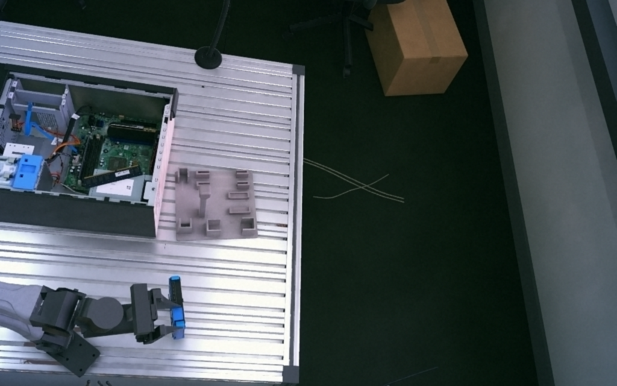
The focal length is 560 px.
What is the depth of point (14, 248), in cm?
137.3
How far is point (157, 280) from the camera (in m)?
1.410
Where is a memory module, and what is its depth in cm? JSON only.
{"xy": [126, 175], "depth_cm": 134.8}
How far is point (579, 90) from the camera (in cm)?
227.6
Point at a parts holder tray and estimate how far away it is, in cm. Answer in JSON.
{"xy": [213, 195], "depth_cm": 154.6}
